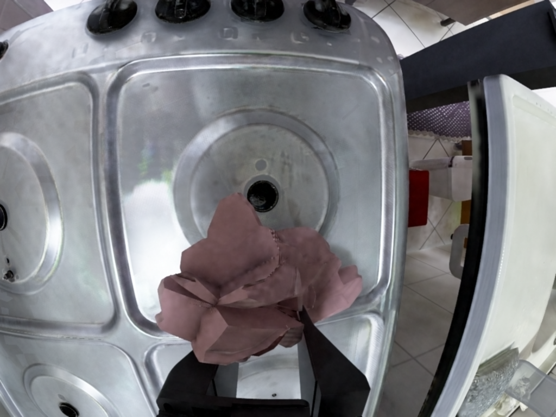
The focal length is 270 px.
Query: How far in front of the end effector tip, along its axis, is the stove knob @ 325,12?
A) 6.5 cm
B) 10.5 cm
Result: A
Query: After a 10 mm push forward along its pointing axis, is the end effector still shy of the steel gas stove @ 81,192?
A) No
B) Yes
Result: B
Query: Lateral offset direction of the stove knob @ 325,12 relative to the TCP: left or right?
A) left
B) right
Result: B
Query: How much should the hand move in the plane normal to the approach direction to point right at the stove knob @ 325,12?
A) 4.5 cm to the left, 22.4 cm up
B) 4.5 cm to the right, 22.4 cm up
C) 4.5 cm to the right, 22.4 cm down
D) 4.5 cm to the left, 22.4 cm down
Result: B
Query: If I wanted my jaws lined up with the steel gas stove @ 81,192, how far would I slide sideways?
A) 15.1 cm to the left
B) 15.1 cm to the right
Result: A
